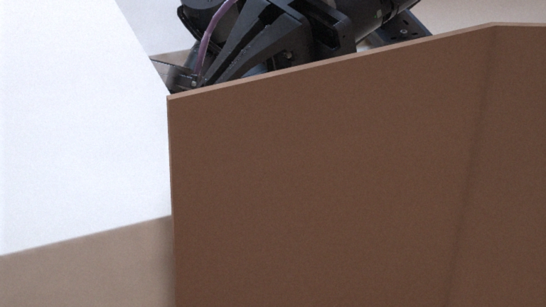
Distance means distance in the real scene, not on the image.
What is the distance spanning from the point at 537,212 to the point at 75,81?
1.249 feet

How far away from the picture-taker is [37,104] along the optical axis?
3.058ft

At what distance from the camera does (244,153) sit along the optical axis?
781mm

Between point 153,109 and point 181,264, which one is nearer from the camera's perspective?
point 181,264

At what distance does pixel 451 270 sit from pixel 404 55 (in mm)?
239

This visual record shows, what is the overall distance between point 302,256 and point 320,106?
0.452ft

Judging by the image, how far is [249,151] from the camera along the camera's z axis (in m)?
0.781

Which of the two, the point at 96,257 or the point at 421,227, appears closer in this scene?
the point at 96,257

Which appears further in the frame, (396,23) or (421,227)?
(396,23)

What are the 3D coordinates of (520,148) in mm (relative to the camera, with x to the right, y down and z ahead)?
(182, -4, 872)

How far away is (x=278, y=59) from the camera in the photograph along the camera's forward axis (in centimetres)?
86.4

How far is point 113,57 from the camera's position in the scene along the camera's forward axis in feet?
3.243

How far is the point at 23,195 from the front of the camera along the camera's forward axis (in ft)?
2.758

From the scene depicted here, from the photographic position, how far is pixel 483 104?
847 millimetres

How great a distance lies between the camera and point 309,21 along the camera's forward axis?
2.804 feet

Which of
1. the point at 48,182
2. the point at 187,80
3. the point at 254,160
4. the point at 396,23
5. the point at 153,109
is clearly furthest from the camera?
the point at 396,23

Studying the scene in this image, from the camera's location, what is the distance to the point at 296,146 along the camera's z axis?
796 mm

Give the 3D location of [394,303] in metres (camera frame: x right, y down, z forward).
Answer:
(0.097, 0.121, 0.951)

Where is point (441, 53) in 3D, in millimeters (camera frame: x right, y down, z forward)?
(114, -67, 799)

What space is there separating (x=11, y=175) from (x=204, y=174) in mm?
166

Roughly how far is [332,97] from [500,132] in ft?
0.498

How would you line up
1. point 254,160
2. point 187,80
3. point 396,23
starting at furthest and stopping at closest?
point 396,23 → point 187,80 → point 254,160

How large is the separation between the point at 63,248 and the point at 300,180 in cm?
16.8
